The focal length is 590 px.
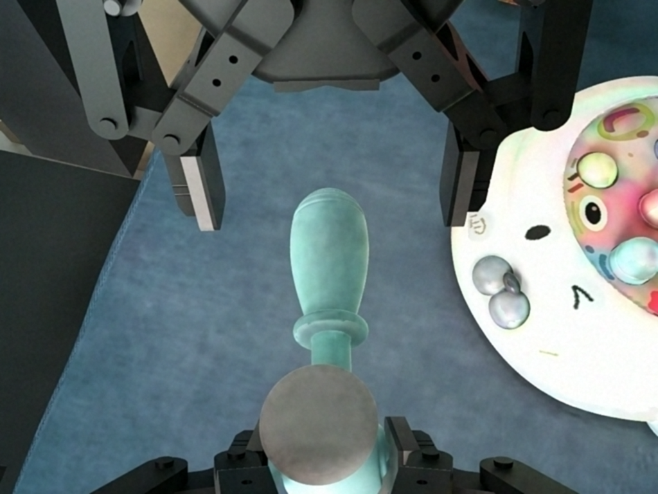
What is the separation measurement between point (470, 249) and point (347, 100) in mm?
138

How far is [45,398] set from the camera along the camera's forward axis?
0.848m

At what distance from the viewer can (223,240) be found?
1.199 ft

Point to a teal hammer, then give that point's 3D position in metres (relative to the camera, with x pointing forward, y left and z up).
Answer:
(330, 457), at (0.157, 0.000, -0.056)

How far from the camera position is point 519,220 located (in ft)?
1.070

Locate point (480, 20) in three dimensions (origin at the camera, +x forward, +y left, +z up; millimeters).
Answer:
(428, -109, 164)

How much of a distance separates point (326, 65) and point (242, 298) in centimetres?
20.8

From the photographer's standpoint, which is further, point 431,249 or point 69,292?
point 69,292

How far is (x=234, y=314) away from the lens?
1.144 feet

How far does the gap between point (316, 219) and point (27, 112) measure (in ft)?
1.858

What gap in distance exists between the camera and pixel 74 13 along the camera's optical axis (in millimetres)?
156

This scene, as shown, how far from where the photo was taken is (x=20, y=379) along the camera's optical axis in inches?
33.77

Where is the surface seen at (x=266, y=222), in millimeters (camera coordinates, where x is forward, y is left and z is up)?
(370, 39, 15)

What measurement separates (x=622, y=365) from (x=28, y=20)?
51.7 centimetres

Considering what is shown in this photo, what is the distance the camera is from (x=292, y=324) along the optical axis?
346 millimetres

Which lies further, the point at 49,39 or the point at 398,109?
the point at 49,39

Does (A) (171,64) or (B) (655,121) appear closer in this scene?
(B) (655,121)

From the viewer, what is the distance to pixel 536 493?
138mm
